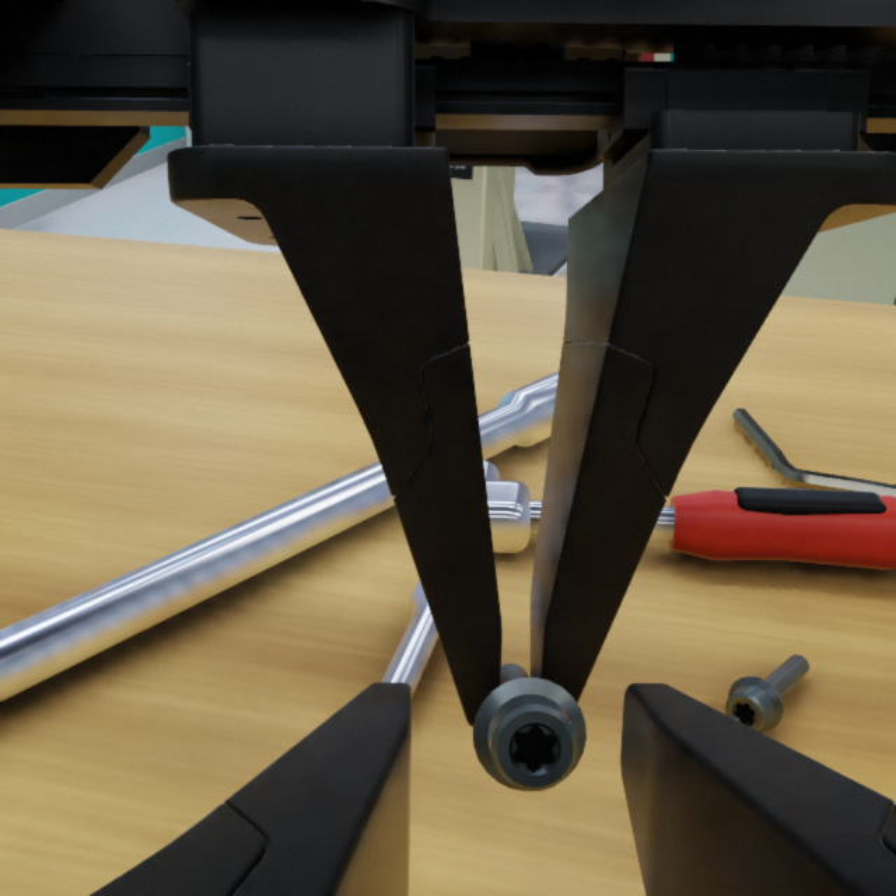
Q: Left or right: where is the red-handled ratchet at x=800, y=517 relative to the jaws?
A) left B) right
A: B)
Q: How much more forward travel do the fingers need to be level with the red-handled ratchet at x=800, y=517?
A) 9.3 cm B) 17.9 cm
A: B)
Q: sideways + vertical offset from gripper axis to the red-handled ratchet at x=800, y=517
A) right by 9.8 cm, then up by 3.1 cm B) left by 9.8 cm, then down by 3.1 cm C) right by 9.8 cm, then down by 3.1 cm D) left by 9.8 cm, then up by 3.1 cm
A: C)
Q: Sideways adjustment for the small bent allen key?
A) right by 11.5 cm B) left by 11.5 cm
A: A)
